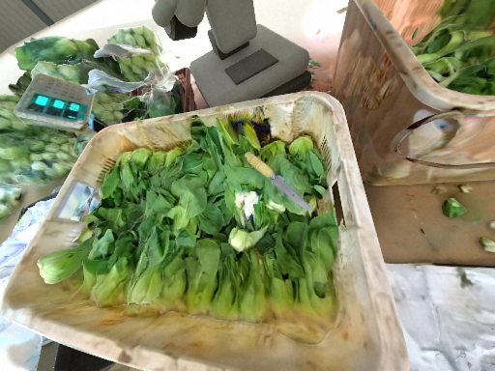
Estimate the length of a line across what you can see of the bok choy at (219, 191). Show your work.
True size ~ 46.4 cm
Edges: (201, 317), (231, 116)
Size in the image = sqrt((231 - 201)**2 + (317 - 116)**2) = 203 px
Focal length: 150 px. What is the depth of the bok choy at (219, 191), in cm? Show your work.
Depth = focal length * true size / size in the image = 150 * 46.4 / 203 = 34.3 cm
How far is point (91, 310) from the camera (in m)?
0.29
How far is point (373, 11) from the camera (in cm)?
36.0
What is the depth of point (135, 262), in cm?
34.3
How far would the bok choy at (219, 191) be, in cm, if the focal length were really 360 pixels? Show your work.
Depth = focal length * true size / size in the image = 360 * 46.4 / 203 = 82.3 cm
